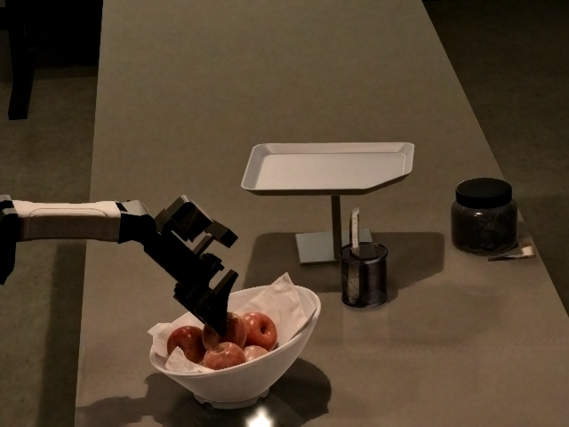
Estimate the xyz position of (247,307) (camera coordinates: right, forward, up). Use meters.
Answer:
(-0.068, 3.717, -0.174)

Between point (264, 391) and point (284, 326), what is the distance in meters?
0.134

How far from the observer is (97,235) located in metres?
3.431

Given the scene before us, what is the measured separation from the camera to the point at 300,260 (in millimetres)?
4136

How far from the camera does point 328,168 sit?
3.987m

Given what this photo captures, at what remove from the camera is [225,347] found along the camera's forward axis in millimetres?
3521

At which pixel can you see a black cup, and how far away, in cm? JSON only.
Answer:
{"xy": [372, 275], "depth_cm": 390.1}

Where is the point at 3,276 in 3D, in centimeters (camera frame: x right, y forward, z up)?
(-47.5, 339.0, -10.6)

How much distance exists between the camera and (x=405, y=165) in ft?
13.044

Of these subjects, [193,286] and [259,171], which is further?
[259,171]

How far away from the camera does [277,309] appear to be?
12.105 ft

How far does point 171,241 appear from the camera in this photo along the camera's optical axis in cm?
348.0

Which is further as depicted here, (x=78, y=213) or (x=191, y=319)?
(x=191, y=319)

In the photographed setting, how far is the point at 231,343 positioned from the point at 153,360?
15.2 centimetres

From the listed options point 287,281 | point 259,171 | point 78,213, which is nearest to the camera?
point 78,213

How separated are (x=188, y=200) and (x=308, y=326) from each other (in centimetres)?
30.4

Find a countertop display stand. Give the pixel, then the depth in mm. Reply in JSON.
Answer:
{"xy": [286, 168], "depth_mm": 3999}

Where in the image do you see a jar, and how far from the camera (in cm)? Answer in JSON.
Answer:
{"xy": [485, 206], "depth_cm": 409.7}

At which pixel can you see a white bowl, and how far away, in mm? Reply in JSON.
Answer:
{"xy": [267, 370], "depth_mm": 3483}

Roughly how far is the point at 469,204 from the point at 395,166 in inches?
8.58

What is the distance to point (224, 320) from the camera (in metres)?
3.535
